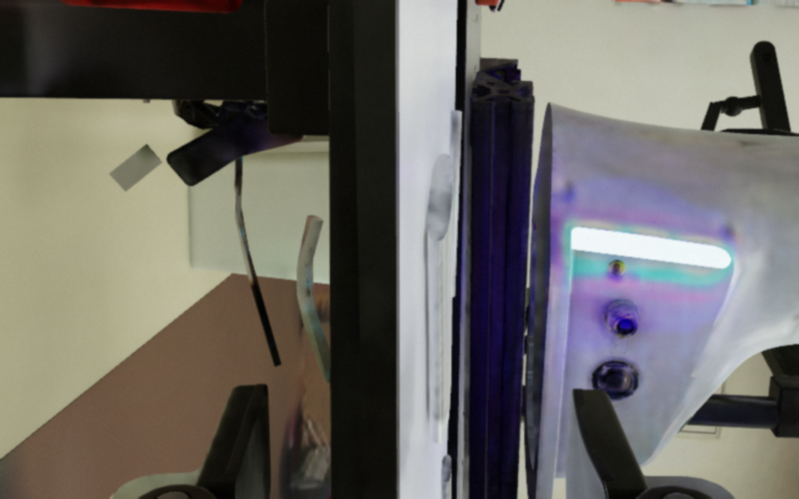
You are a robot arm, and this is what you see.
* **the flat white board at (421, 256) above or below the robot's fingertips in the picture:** above
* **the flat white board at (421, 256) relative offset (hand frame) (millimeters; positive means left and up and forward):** -1, 28, 20
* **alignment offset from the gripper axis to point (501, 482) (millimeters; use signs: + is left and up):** -49, -166
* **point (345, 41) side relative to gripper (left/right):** left
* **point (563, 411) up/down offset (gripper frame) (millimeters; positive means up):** -130
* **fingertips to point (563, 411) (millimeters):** 319
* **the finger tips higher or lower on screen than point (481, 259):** lower
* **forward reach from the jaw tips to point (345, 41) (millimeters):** 55
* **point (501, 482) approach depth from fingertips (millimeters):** 271
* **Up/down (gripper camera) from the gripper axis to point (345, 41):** up
